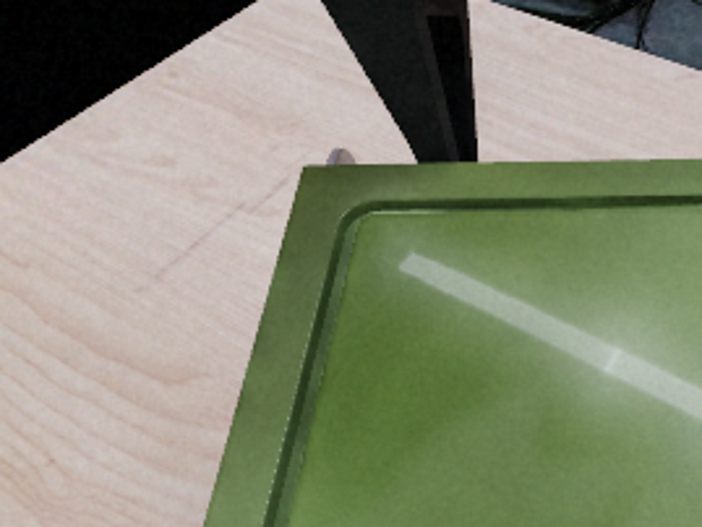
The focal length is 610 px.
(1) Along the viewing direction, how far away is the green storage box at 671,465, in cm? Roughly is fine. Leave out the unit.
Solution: 8
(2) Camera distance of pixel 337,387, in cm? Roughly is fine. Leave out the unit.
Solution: 11
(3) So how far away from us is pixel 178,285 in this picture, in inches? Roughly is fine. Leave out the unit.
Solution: 15
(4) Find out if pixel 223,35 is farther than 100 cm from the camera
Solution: No
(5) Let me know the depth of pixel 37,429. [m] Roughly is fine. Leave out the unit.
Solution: 0.35
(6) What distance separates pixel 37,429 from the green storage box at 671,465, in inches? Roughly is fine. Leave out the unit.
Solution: 13
